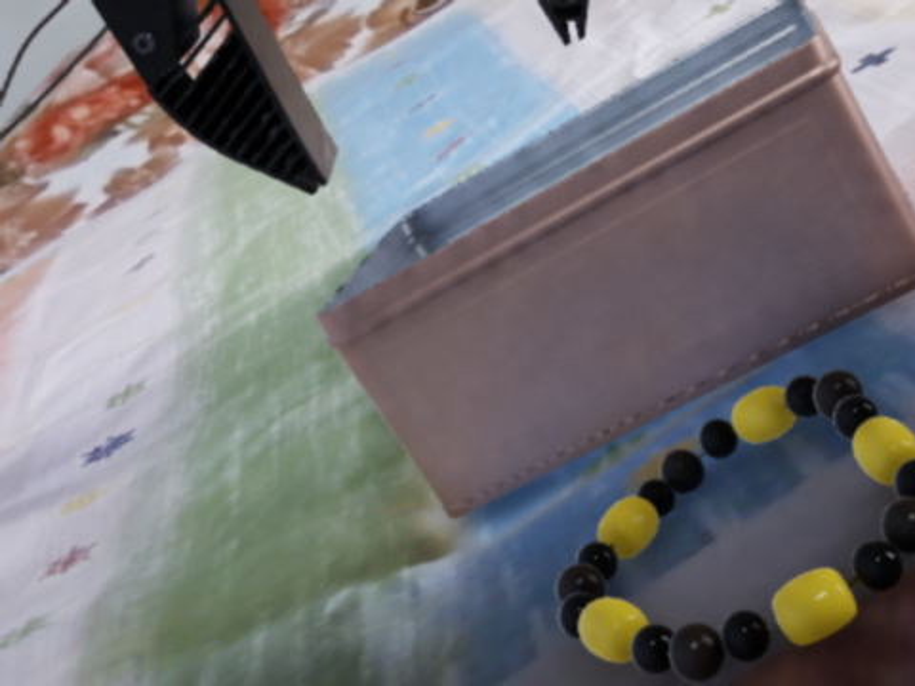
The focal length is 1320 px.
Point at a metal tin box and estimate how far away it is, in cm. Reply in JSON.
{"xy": [473, 366], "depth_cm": 34.0}
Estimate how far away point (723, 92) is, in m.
0.311
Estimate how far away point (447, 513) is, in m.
0.359
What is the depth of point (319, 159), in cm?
29.8
